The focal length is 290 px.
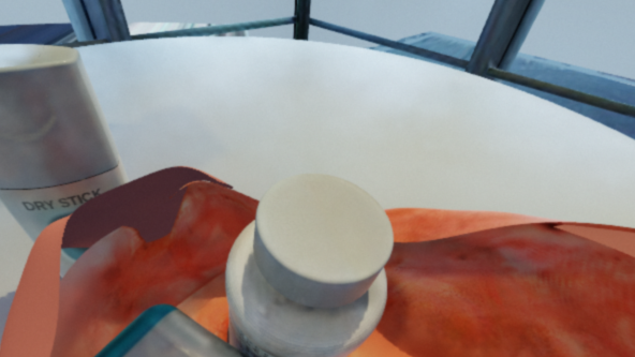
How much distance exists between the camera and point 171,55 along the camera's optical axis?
0.49m

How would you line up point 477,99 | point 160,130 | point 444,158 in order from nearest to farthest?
point 160,130, point 444,158, point 477,99

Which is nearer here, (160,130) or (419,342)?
(419,342)

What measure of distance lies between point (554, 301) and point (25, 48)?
0.855 ft

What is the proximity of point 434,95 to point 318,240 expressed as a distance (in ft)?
1.49

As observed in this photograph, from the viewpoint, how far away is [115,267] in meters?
0.12

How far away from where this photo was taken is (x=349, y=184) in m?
0.10

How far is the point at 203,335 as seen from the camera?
0.08 m

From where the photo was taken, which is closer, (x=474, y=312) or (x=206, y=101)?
(x=474, y=312)

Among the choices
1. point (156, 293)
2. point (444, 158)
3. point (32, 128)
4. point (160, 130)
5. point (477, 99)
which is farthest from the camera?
point (477, 99)

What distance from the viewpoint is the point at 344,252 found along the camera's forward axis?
7.5 cm

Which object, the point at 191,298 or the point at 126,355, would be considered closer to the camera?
the point at 126,355

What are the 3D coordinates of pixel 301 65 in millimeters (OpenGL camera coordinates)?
(-28, 194, -518)

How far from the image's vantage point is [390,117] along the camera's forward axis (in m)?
0.39

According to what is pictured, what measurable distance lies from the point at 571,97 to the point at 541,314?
3.699 ft

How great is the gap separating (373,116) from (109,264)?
0.33 metres

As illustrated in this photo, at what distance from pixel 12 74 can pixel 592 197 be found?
412 millimetres

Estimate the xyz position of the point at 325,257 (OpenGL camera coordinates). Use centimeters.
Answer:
(0.2, -2.0, -7.2)

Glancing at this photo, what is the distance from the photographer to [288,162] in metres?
0.28

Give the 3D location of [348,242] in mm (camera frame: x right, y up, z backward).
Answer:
(8, -17, -77)

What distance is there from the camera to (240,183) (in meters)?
0.24

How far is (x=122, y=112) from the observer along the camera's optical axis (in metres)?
0.32

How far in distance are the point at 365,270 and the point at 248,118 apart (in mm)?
298
